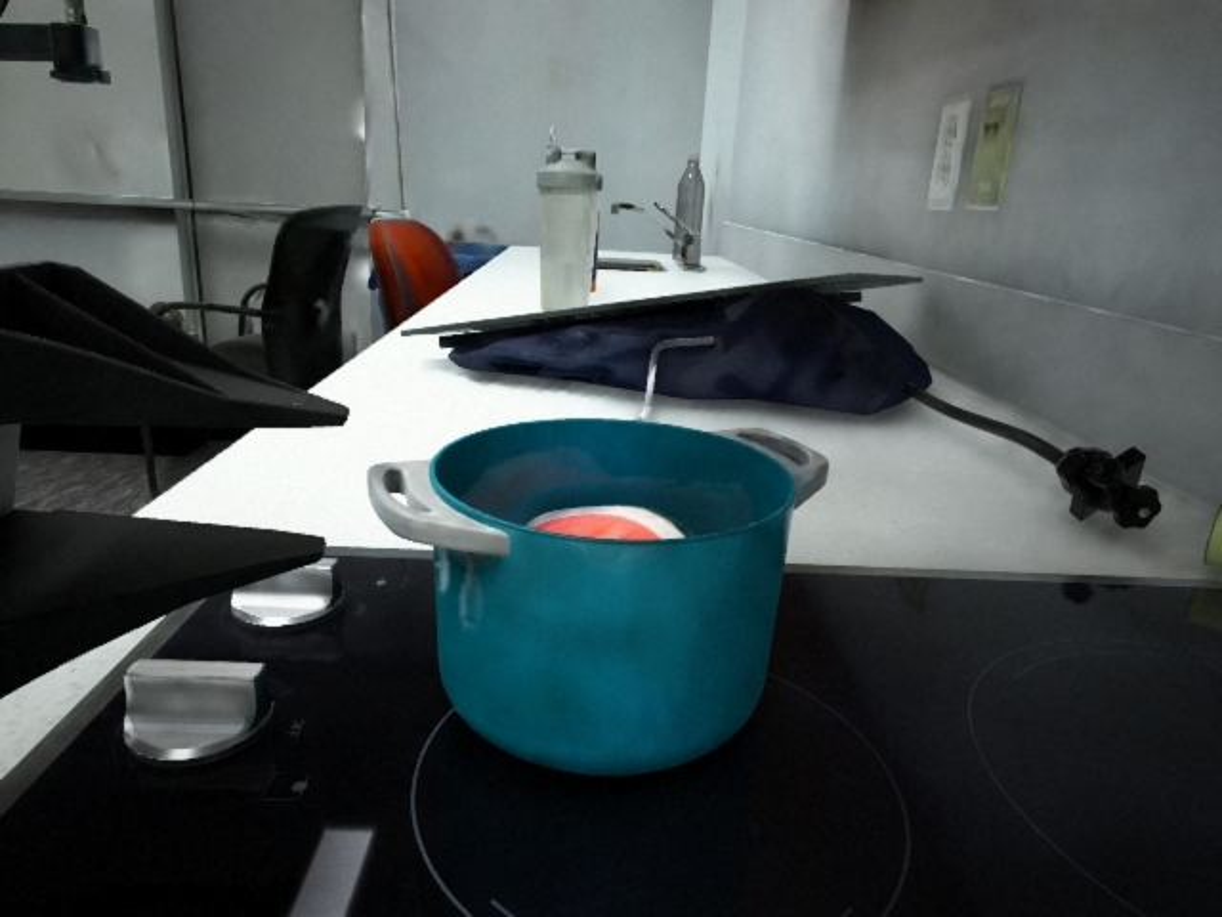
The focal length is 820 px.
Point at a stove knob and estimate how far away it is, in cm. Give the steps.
Location: (180, 715)
Edge pixels: (199, 661), (199, 763)
Apparent size = 763 - 661 = 102 px
True size ~ 3.0 cm
Depth = focal length * true size / apparent size = 820 * 3.0 / 102 = 24.1 cm
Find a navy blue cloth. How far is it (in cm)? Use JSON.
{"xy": [737, 346], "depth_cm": 66.2}
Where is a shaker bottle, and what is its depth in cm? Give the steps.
Location: (568, 256)
Edge pixels: (538, 218), (597, 218)
Apparent size = 597 - 538 = 59 px
True size ~ 8.1 cm
Depth = focal length * true size / apparent size = 820 * 8.1 / 59 = 112.6 cm
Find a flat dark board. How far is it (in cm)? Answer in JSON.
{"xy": [644, 304], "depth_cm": 70.3}
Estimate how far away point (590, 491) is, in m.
0.317
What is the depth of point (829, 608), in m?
0.347
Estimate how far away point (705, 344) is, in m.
0.675
